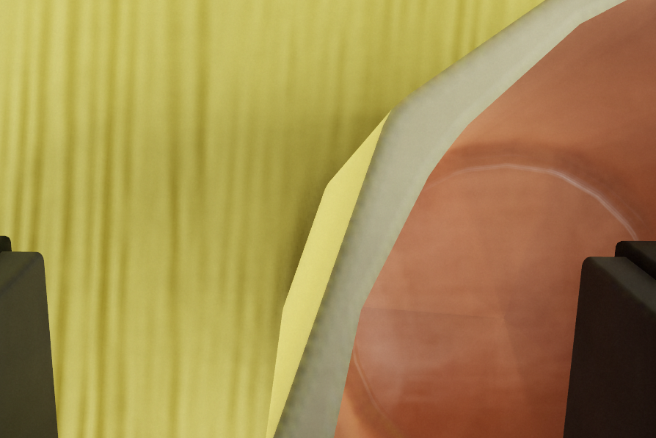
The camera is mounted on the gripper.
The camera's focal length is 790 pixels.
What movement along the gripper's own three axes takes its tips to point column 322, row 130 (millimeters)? 4 millimetres to the right, then 9 millimetres up, then 90 millimetres forward
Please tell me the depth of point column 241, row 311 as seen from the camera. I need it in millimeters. 151 millimetres
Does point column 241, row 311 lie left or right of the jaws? left
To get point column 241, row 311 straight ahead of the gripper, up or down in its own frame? down
